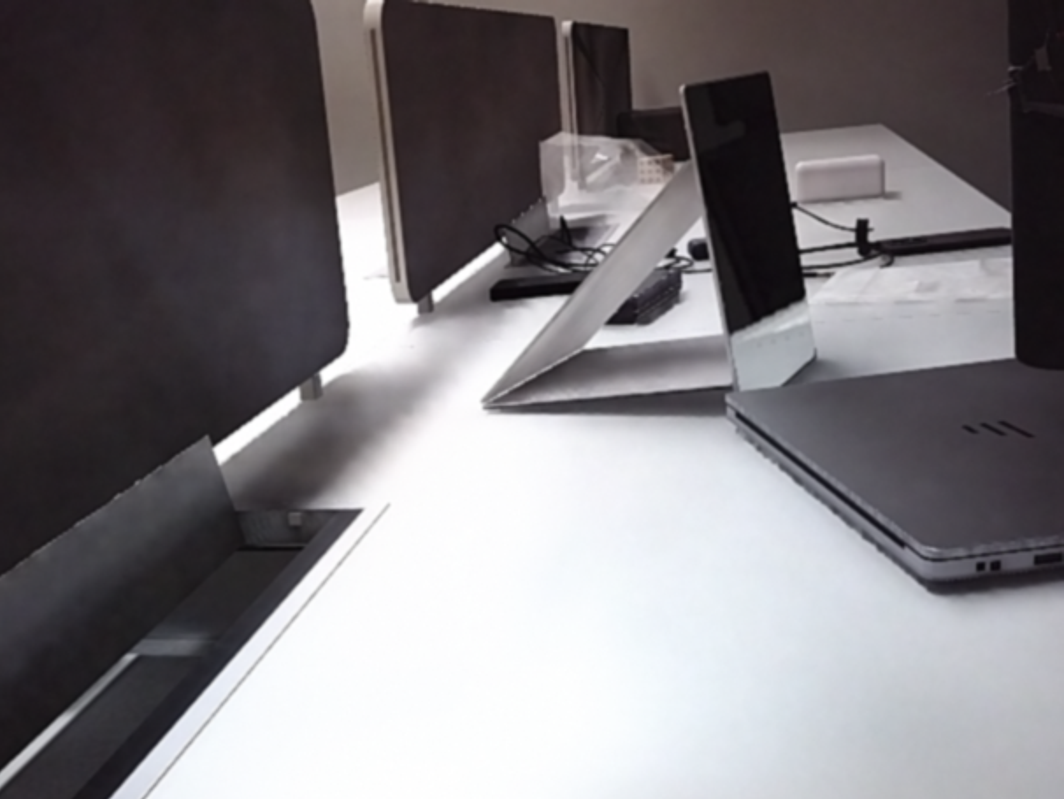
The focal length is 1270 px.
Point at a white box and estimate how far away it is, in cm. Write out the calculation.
Pixel: (815, 183)
Edges: (795, 183), (884, 175)
Span in the image = √((884 − 795)² + (183 − 175)²) = 89 px
Actual span ≈ 13.3 cm
Distance from the camera = focal length × actual span / span in the image = 1270 × 13.3 / 89 = 189.8 cm
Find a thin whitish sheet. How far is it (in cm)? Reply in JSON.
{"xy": [938, 274], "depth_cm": 133.3}
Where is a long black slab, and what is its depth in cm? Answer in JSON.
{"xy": [896, 246], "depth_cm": 147.8}
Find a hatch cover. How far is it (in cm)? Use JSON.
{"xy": [27, 634], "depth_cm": 60.6}
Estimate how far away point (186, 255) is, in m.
0.87
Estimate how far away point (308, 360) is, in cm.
109.4
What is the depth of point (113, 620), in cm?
67.4
